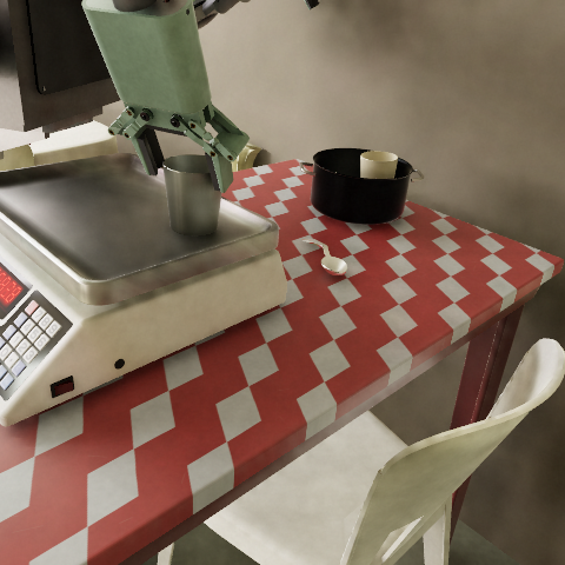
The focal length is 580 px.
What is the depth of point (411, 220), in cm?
102.2
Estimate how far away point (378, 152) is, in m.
1.06
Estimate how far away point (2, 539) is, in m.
0.41
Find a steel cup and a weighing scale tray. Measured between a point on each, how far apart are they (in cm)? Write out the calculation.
Steel cup: pixel (197, 200), depth ≈ 62.3 cm
Weighing scale tray: pixel (100, 225), depth ≈ 65.2 cm
Gap in the image plane ≈ 11.6 cm
Depth gap = 65.2 - 62.3 = 2.9 cm
Distance = √(gap in the image plane² + depth gap²) = √(11.6² + 2.9²) = 12.0 cm
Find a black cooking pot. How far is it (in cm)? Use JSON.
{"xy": [337, 192], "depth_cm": 96.4}
